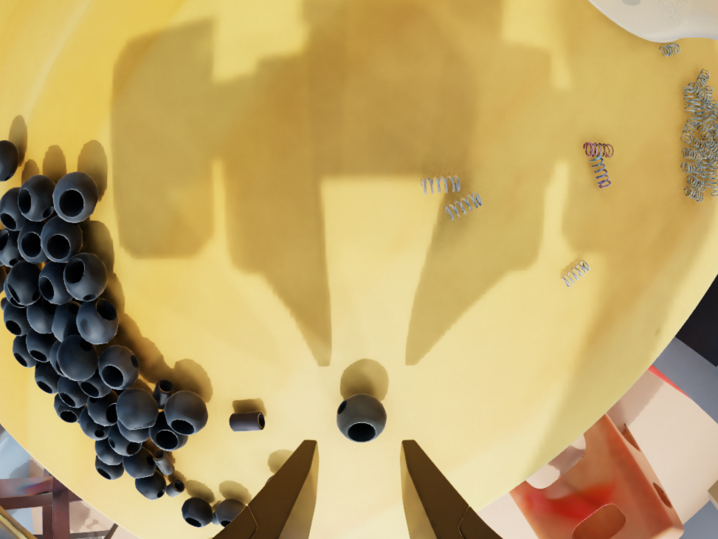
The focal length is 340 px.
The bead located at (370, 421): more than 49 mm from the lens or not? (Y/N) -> Y
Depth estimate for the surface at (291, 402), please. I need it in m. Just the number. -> 0.124
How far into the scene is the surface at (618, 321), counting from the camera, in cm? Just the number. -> 11.4
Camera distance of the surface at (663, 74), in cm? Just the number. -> 8.2
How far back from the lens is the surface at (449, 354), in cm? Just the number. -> 11.7
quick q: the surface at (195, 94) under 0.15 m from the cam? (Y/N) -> Y
